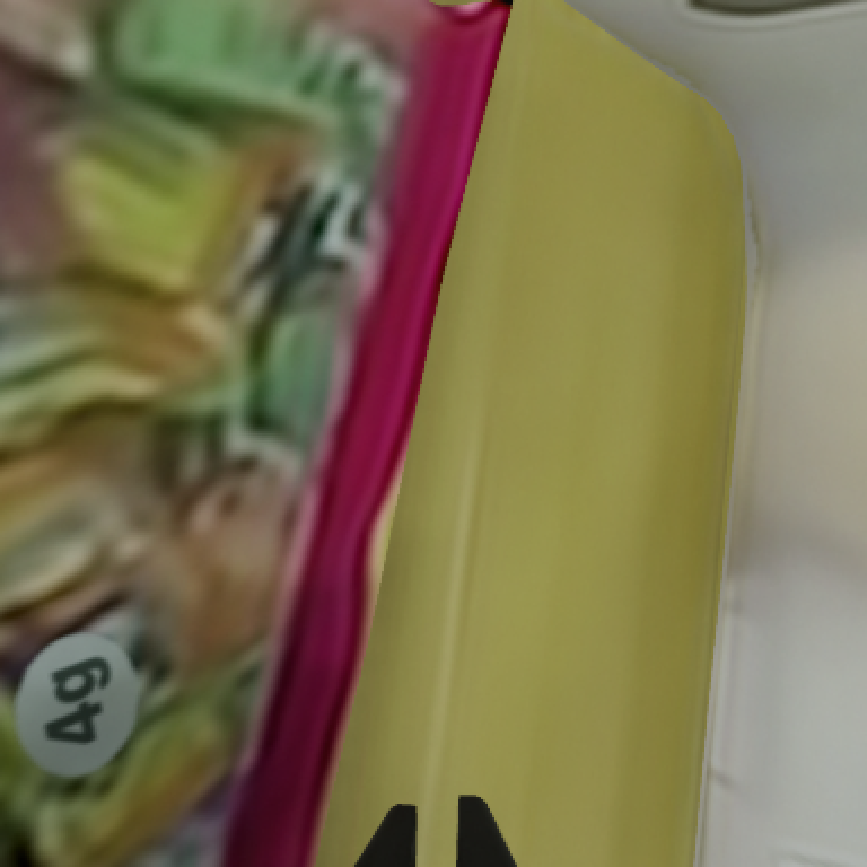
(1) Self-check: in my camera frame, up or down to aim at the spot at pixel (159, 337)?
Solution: up
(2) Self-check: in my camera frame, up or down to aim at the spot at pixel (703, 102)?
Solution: up
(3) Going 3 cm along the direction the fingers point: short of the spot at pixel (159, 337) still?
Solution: no
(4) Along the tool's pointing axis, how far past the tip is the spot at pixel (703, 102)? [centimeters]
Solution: 16.6 cm
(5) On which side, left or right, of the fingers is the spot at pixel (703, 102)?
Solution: right
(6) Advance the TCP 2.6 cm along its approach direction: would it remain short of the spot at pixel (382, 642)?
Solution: yes
